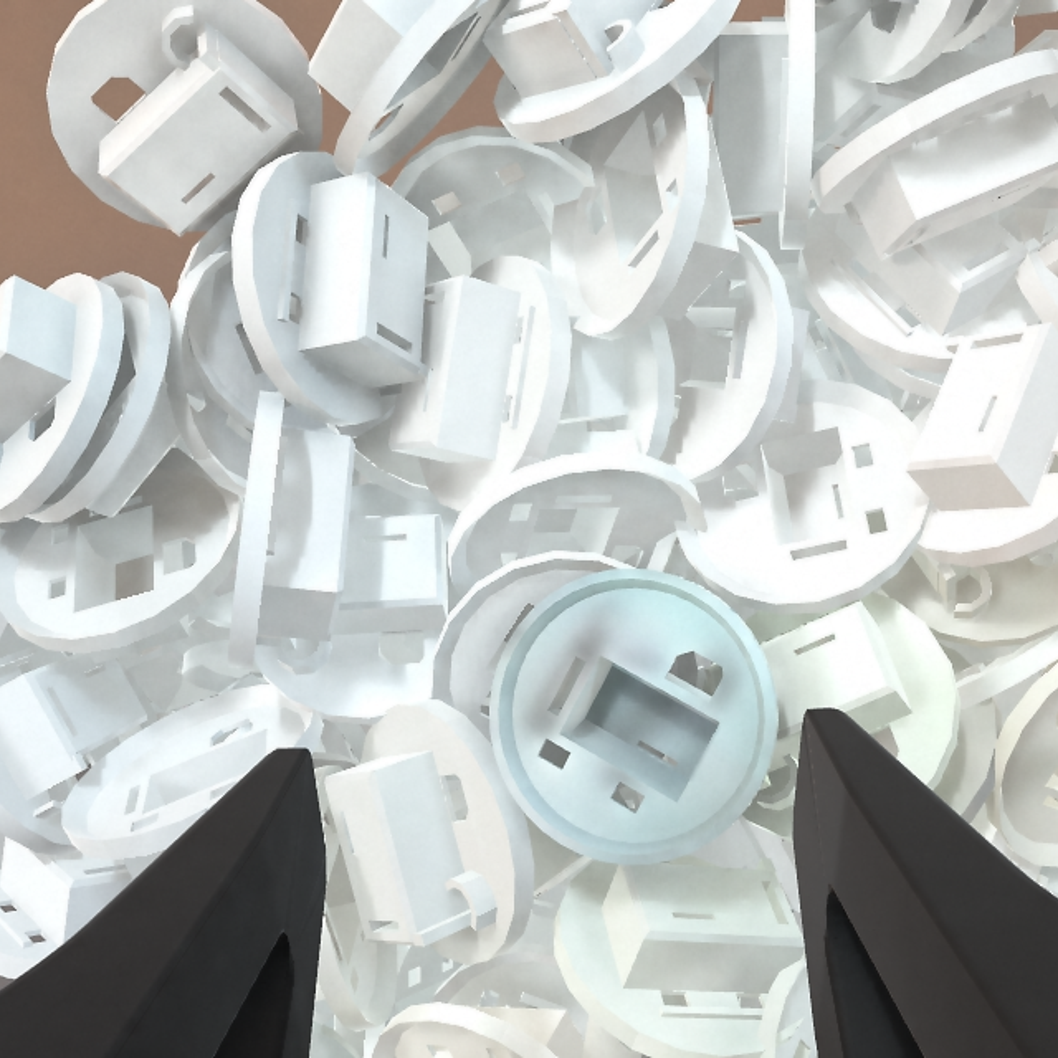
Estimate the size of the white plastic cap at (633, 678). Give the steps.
True size ≈ 3.3 cm
Edges: (633, 568), (633, 864)
Size in the image = 864 - 568 = 296 px
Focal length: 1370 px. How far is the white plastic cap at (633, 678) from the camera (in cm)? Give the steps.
Distance from the camera = focal length × true size / size in the image = 1370 × 3.3 / 296 = 15.3 cm
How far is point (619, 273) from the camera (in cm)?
16.5
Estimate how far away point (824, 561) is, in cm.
16.9
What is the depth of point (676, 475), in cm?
16.7
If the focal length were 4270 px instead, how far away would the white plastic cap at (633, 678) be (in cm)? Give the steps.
Distance from the camera = focal length × true size / size in the image = 4270 × 3.3 / 296 = 47.6 cm
